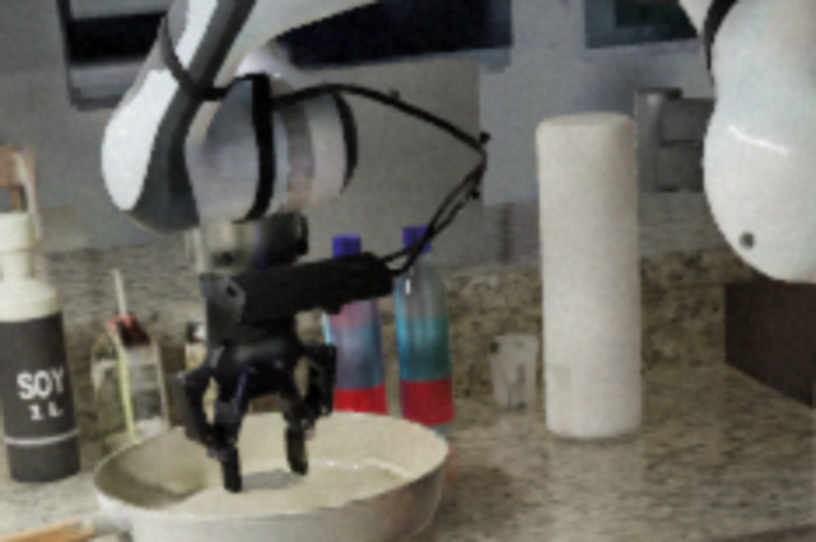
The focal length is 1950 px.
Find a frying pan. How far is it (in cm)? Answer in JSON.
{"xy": [155, 522], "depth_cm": 147.6}
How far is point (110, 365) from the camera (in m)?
1.777
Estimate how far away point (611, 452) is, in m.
1.725
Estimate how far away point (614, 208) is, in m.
1.699
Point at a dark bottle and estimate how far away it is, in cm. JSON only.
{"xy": [26, 410], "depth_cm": 173.3}
